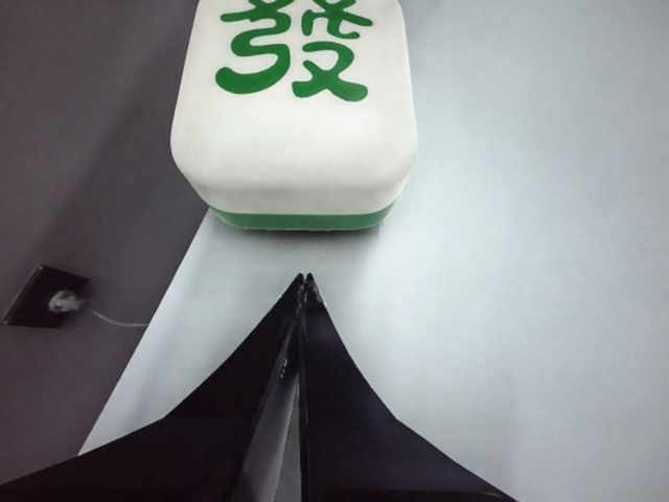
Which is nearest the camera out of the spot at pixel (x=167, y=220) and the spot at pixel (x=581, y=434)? The spot at pixel (x=581, y=434)
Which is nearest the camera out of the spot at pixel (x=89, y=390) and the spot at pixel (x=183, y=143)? The spot at pixel (x=183, y=143)
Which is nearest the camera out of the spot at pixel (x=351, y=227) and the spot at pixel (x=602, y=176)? The spot at pixel (x=351, y=227)
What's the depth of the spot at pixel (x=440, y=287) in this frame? 5.4 inches
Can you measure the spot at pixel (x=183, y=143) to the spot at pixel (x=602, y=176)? 8.1 inches
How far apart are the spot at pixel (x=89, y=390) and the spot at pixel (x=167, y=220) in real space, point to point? 14.3 inches
